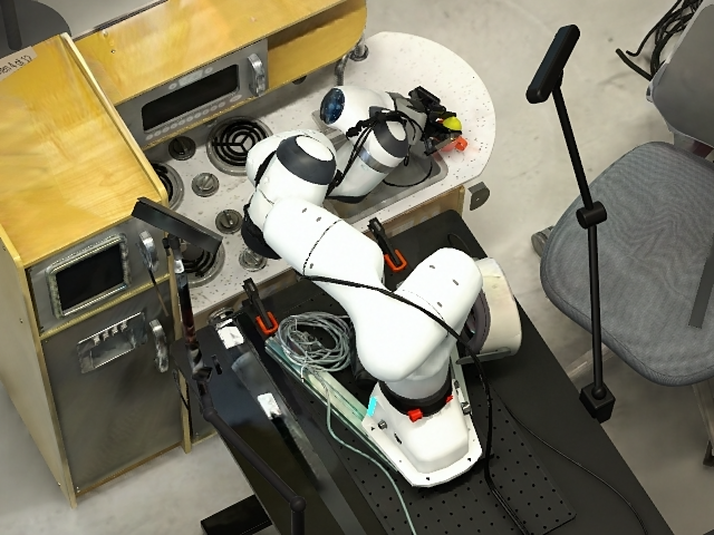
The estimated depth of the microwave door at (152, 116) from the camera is 414 centimeters.
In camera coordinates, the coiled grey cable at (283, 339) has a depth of 404 centimeters.
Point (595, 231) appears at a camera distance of 401 centimeters.
